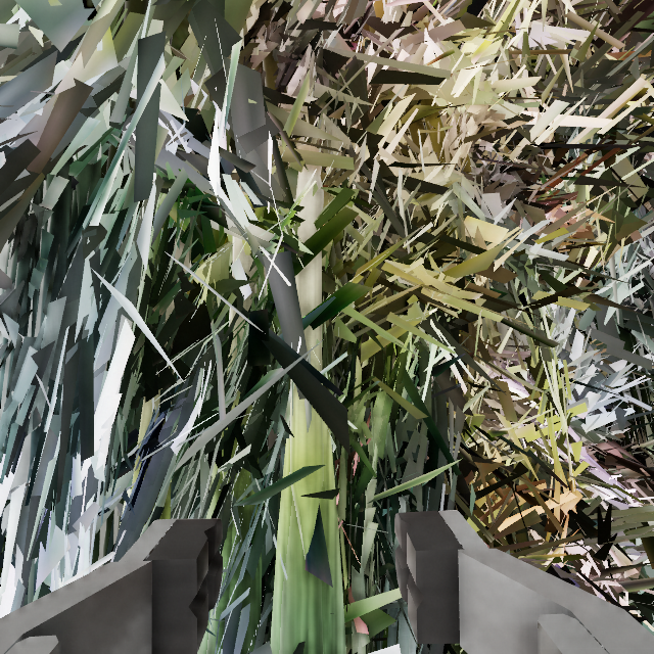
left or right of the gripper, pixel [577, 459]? Easy: right.
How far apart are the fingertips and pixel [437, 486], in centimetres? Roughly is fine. Looks like 21 centimetres.
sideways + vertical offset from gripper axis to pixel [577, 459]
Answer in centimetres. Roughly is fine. The gripper should go 19 centimetres right and 4 centimetres down.
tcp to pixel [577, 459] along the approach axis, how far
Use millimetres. 151 millimetres forward.
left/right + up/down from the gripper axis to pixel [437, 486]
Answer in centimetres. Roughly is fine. Aligning the claw with pixel [437, 486] in the gripper's own frame takes 10 centimetres right and 7 centimetres down.
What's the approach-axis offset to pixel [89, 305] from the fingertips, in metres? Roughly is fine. Still 0.15 metres.
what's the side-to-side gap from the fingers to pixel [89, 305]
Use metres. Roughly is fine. 0.15 metres left or so.
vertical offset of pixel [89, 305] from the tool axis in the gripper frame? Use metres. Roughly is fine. The TCP, moving up or down in the end effector's frame to center on pixel [89, 305], needs to go 0.07 metres up.
